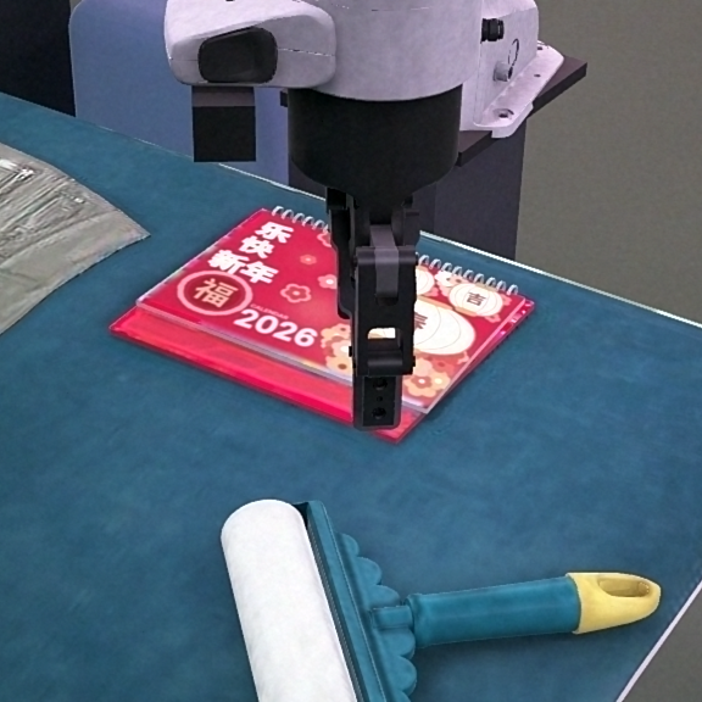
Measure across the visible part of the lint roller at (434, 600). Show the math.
True size ≈ 21.7 cm
Opposite edges: (235, 600), (659, 600)
Size in the image = 659 - 235 = 424 px
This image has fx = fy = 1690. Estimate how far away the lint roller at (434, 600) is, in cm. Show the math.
Distance from the camera = focal length * true size / size in the image = 1690 * 21.7 / 424 = 86.5 cm
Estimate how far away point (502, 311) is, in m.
1.102
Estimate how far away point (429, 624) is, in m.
0.835
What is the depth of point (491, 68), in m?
1.314
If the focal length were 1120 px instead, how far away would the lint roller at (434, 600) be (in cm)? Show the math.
Distance from the camera = focal length * true size / size in the image = 1120 * 21.7 / 424 = 57.3 cm
